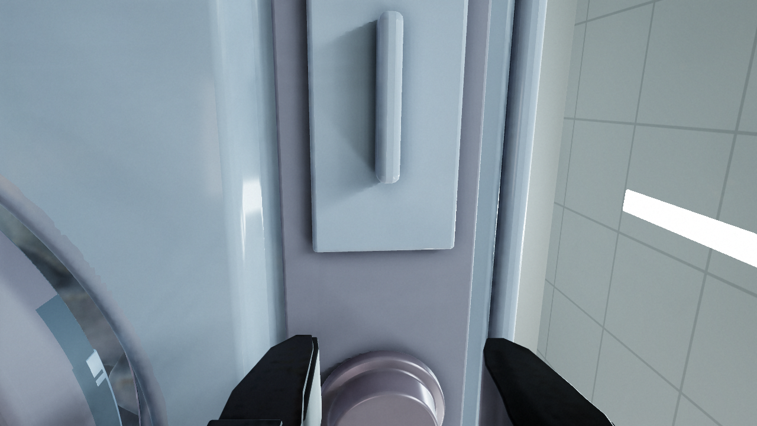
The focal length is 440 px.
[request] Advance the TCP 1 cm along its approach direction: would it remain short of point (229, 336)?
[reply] yep
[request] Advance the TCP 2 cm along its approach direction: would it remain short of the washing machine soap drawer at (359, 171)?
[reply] yep
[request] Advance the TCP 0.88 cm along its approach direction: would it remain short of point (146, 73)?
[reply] yep
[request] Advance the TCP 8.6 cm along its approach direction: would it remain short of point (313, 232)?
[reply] nope
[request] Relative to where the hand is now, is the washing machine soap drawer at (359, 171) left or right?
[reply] left
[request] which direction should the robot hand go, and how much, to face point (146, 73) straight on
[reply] You'd go 6.8 cm left and 7.8 cm up.
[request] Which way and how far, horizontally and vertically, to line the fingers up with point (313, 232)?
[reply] Slide 2.7 cm left and 2.8 cm up.
